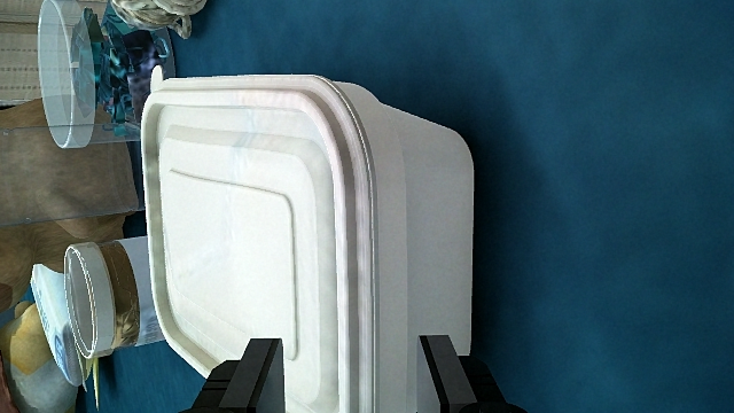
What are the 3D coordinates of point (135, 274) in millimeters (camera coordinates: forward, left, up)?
(485, 163, -48)

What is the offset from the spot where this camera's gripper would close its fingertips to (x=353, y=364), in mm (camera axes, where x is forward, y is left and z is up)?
(50, 0, -6)

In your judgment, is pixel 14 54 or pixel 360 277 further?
pixel 14 54

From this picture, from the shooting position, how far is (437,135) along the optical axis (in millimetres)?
226

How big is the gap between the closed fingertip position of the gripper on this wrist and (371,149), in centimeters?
7.0

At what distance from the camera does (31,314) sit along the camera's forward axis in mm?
828

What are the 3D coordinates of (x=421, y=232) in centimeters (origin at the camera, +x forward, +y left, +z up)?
(21.5, -1.7, -0.8)

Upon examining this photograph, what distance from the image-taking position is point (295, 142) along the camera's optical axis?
0.723ft

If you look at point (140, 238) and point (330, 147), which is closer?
point (330, 147)

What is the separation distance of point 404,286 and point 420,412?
0.058m

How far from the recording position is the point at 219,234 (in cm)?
26.7

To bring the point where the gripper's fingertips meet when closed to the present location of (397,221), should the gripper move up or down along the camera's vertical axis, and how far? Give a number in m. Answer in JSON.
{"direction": "up", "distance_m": 0.036}

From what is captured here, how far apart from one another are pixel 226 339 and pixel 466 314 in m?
0.099

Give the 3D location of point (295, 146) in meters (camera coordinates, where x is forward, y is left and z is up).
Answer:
(0.219, 0.023, 0.019)

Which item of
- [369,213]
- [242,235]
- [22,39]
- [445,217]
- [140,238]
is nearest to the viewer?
[369,213]

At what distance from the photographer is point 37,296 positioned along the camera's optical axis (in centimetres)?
75.4

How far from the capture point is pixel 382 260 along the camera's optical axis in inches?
7.83

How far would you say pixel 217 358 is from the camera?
302 mm

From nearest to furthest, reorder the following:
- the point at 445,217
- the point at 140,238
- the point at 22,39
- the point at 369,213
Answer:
the point at 369,213, the point at 445,217, the point at 140,238, the point at 22,39

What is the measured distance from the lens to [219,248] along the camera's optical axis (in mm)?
268

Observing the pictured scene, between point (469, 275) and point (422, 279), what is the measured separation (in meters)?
0.031

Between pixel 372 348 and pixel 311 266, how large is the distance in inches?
1.30

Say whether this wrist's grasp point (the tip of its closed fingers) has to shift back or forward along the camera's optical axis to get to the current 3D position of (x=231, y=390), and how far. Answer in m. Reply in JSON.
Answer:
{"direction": "back", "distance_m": 0.026}

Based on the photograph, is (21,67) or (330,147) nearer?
(330,147)

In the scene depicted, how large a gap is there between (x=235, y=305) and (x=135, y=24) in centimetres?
24.0

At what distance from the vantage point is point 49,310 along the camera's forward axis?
0.701 metres

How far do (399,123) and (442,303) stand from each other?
6.2cm
